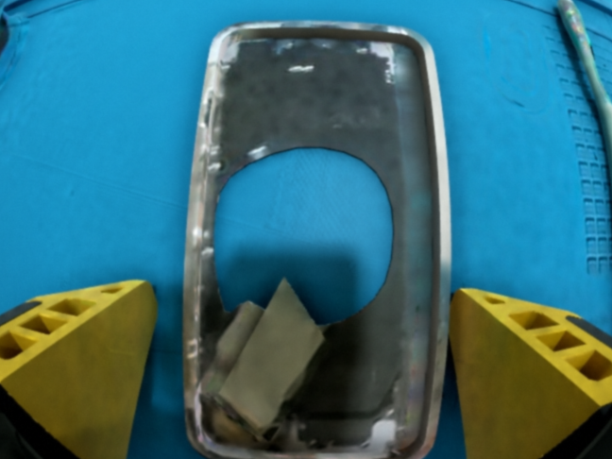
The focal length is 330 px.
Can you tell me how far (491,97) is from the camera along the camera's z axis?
109 millimetres

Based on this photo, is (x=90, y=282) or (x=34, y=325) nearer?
(x=34, y=325)

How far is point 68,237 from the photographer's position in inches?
4.10

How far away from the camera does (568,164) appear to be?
4.15 inches

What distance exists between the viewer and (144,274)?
0.336ft

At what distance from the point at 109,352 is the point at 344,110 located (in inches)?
3.99

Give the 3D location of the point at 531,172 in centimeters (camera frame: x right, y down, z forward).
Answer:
(8.5, -2.1, 10.5)

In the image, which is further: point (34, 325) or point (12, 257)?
point (12, 257)

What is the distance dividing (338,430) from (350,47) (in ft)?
0.433

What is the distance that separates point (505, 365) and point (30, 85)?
21.2 cm

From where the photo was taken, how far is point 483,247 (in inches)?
4.03

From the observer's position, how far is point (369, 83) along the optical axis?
0.107m

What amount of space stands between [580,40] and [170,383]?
0.731 feet

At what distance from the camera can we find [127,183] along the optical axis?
10.6 centimetres

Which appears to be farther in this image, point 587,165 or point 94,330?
point 587,165

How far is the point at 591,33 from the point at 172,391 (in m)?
0.261

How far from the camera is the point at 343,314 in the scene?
0.101 meters

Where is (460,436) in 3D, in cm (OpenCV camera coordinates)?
(5.5, 7.4, 9.5)

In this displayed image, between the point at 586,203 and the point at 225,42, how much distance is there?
0.155 meters

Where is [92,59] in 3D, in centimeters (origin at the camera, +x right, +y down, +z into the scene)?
(-9.4, -7.5, 11.3)

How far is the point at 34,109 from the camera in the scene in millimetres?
111
